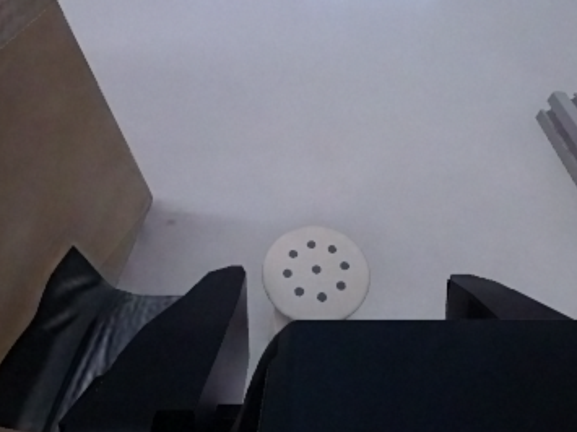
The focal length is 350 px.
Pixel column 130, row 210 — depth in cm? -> about 15.0cm
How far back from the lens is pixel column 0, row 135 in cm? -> about 8.5cm
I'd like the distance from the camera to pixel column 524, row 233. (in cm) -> about 16.1cm
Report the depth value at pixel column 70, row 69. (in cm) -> about 10.6cm
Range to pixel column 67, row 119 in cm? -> about 10.7cm
